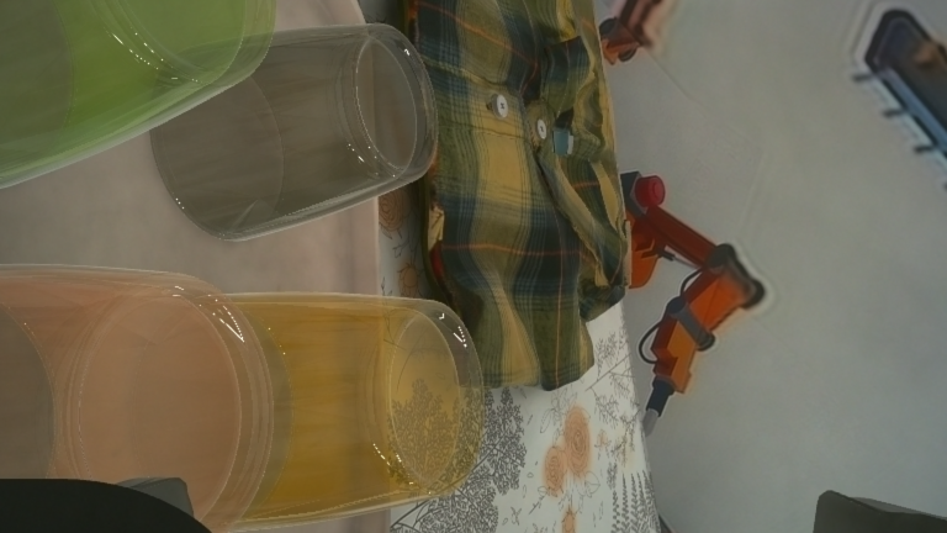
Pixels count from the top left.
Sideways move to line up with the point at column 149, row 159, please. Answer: Best guess: 11.6cm to the left.
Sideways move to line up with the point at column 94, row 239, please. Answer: Best guess: 12.5cm to the left.
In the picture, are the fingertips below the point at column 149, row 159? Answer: Yes.
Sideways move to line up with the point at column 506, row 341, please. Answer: Best guess: 1.2cm to the right.
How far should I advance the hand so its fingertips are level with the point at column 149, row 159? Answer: Around 20.0cm to go.
